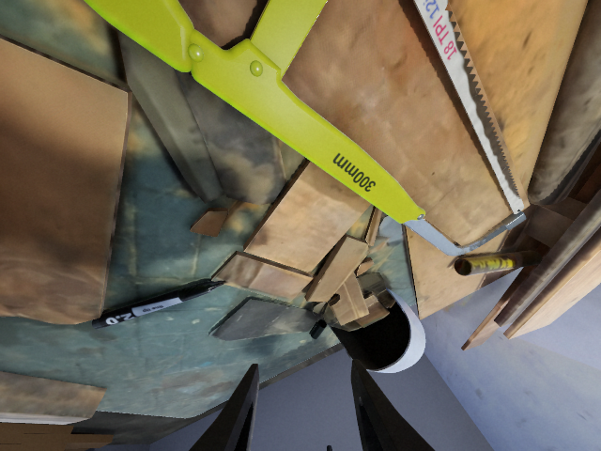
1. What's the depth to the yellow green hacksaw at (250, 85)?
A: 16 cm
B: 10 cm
B
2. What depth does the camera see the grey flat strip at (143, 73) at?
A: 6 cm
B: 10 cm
B
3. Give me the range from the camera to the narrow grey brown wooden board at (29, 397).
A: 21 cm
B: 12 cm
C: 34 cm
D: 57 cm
A
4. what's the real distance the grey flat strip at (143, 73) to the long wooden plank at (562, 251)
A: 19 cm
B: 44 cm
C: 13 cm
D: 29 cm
B
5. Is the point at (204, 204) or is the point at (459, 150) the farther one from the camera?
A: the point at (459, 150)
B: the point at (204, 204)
A
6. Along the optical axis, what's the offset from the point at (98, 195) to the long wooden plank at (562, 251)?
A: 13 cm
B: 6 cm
A
